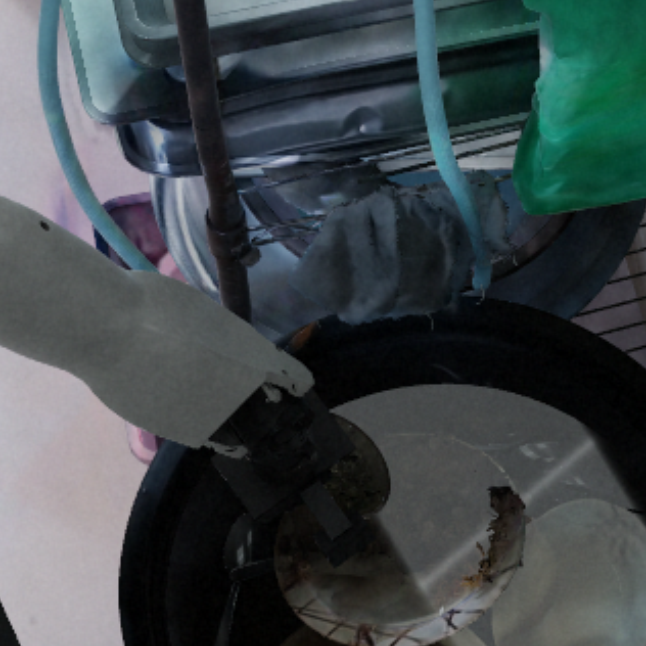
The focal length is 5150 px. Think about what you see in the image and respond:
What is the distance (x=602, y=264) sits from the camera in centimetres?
464.4

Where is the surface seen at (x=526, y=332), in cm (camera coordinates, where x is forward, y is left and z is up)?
(435.4, -17.2, -0.8)

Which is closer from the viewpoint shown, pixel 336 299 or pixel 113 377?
pixel 113 377

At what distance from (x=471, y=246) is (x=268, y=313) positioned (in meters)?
0.41

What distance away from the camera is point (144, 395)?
13.183ft

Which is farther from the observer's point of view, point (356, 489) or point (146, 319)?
point (356, 489)

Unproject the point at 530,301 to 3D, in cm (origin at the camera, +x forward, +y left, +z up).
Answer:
(461.4, -18.6, 1.9)

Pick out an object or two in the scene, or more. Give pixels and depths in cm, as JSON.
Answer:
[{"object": "light blue hose", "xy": [113, 236], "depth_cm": 437.2}]

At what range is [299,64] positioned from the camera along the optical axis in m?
4.14

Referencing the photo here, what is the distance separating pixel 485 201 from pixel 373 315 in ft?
0.52

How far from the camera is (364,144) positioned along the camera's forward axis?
419.4 centimetres

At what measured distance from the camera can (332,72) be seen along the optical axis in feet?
13.59

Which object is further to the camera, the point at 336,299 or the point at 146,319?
the point at 336,299

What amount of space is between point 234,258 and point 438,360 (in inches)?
10.97

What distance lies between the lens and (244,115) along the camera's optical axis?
4.16 metres

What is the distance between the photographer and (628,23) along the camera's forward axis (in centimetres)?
395.4

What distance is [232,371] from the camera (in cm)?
402.4

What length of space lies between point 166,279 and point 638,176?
41.0 centimetres
